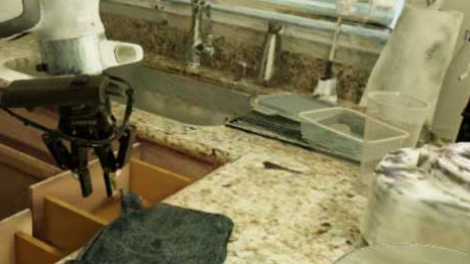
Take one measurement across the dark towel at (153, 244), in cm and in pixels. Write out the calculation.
Physical span ≈ 19.3 cm
Edges: (90, 238), (226, 251)
Apparent span = √((226 − 90)² + (251 − 238)²) = 137 px
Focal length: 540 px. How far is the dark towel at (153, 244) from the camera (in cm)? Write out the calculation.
Depth = focal length × physical span ÷ apparent span = 540 × 19.3 ÷ 137 = 76.1 cm
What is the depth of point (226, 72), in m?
1.778
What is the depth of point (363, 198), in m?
0.991
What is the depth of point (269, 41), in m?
1.604
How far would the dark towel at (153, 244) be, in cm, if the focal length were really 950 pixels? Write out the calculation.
Depth = focal length × physical span ÷ apparent span = 950 × 19.3 ÷ 137 = 133.8 cm
